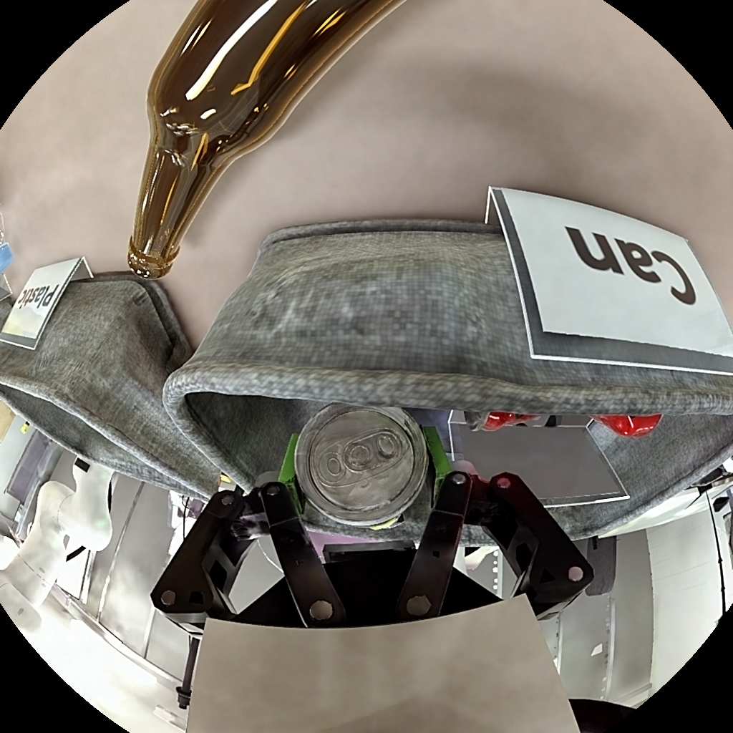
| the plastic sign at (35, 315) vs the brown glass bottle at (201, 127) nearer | The brown glass bottle |
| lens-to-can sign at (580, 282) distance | 0.08m |
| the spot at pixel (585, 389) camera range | 0.06m |
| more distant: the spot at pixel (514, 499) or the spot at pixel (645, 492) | The spot at pixel (645, 492) |
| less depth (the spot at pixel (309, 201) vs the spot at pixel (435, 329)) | The spot at pixel (435, 329) |
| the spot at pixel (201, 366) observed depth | 0.07m |
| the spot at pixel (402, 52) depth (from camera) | 0.07m |
